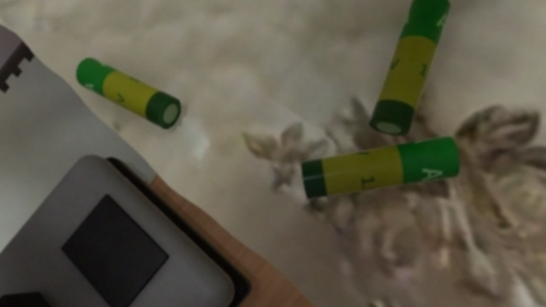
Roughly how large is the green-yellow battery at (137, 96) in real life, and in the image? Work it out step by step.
Real size ≈ 5.1 cm
Endpoints: (78, 67), (177, 117)
Size in pixels = √((177 − 78)² + (117 − 67)²) = 111 px
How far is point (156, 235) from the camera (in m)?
0.68
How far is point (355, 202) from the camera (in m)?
0.13
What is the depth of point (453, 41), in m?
0.13
